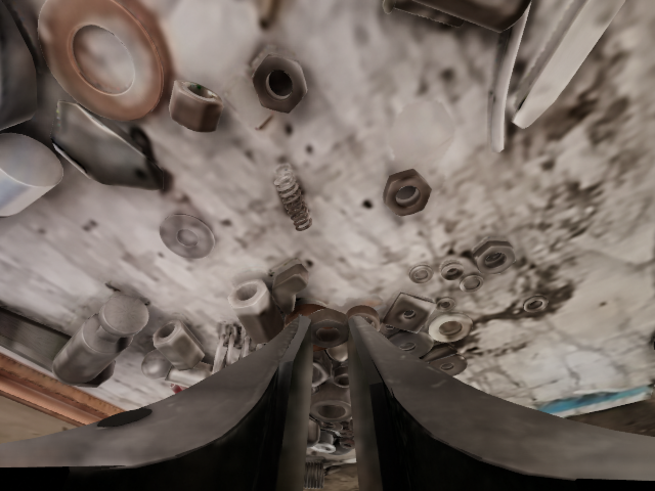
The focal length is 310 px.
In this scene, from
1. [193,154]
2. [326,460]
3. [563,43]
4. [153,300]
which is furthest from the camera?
[326,460]

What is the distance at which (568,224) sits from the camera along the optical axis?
0.381ft

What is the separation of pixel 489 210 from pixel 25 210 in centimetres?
17.0

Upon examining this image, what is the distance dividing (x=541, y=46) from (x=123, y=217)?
0.472ft

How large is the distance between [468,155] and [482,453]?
98mm

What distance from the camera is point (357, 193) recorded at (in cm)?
11.0

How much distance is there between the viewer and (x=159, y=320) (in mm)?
151

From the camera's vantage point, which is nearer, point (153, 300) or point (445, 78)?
point (445, 78)

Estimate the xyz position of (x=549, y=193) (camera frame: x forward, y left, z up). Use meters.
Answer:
(0.109, -0.077, 0.018)

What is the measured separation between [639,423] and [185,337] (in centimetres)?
28.5

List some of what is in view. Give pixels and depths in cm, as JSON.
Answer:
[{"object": "angular metal scrap", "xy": [98, 144], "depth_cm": 9.8}, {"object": "copper washer", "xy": [141, 48], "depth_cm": 8.3}, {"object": "long nut", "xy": [170, 340], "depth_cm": 13.9}, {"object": "dark coil spring", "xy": [315, 472], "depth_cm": 23.3}, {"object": "hex spacer", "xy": [264, 322], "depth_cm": 12.7}]

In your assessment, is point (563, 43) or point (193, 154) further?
point (193, 154)

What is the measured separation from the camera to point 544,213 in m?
0.114

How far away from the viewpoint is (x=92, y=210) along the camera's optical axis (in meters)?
0.116

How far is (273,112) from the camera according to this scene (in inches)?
3.73

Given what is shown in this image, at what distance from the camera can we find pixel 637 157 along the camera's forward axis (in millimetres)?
101

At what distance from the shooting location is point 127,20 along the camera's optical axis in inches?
3.13

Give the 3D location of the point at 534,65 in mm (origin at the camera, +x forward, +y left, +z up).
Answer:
(87, -57, 49)
